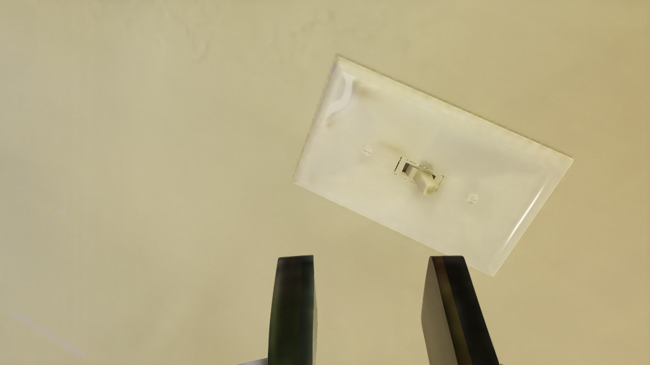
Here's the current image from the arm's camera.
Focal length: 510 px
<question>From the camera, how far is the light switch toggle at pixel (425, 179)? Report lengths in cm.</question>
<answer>26.1 cm</answer>
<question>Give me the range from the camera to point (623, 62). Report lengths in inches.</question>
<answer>8.7 in</answer>
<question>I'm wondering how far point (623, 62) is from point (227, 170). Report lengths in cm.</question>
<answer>21.5 cm</answer>
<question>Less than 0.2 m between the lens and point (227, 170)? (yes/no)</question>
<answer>no</answer>
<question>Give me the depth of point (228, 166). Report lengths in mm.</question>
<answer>312 mm</answer>
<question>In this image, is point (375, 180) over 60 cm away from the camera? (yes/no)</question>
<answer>no</answer>
